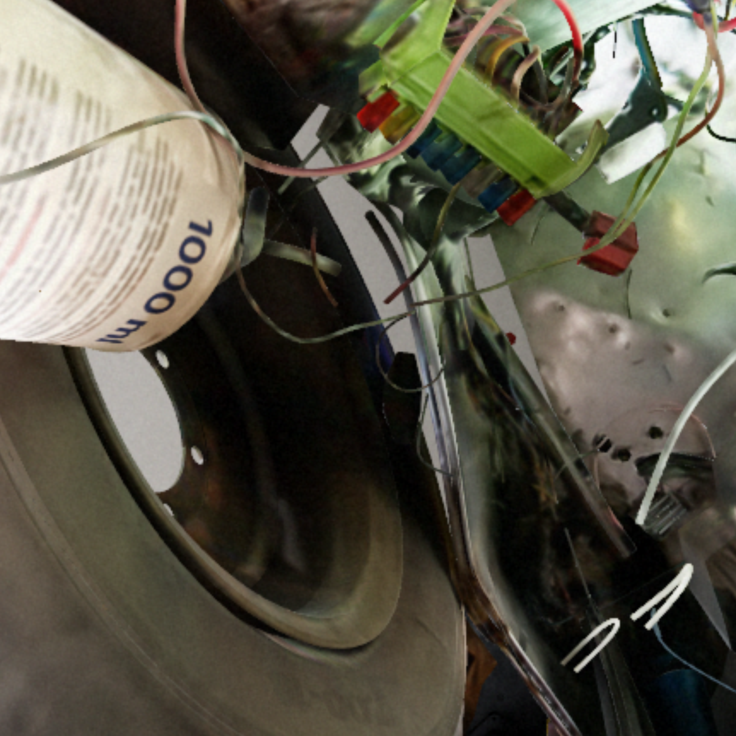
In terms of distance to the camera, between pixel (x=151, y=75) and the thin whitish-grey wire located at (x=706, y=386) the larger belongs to the thin whitish-grey wire located at (x=706, y=386).
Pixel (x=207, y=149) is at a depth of 20 cm.
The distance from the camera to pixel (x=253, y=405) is 66 cm.
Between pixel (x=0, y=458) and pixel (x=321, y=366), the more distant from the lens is pixel (x=321, y=366).
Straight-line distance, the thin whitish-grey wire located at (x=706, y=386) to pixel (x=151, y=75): 26 cm.
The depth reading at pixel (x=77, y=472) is 25 cm.
